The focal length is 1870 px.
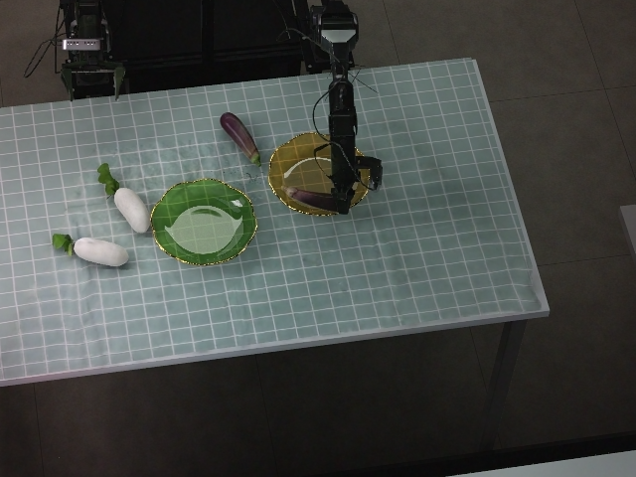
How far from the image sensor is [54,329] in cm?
422.5

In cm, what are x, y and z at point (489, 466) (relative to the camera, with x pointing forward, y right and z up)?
(491.7, 45.0, -59.9)

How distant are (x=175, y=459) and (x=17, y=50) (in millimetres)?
1476

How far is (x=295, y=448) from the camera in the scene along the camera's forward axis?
4931mm

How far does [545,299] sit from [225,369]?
3.539ft

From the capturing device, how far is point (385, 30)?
5.774 meters

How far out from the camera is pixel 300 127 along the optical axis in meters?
4.590

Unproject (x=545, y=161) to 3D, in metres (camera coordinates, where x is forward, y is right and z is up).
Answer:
(5.516, 0.669, 0.227)

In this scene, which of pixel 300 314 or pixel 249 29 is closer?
pixel 300 314

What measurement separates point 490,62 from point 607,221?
0.661 metres

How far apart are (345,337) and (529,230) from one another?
1.266m

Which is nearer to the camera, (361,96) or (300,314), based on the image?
(300,314)

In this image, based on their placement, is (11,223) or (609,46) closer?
(11,223)

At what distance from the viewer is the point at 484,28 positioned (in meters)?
5.800

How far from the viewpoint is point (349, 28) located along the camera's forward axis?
4.326 meters

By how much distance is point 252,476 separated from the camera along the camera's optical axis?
192.06 inches

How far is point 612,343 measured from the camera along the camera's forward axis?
5.169m

